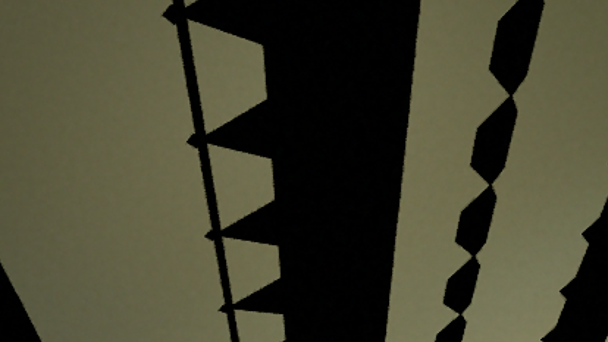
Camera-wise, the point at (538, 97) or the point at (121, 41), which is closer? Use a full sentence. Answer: Between the point at (538, 97) and the point at (121, 41), the lens is nearest to the point at (121, 41).
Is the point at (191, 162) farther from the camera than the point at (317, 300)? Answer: No.
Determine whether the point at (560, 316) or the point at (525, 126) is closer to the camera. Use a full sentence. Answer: Weighing the point at (560, 316) against the point at (525, 126) for camera distance, the nearer is the point at (525, 126).
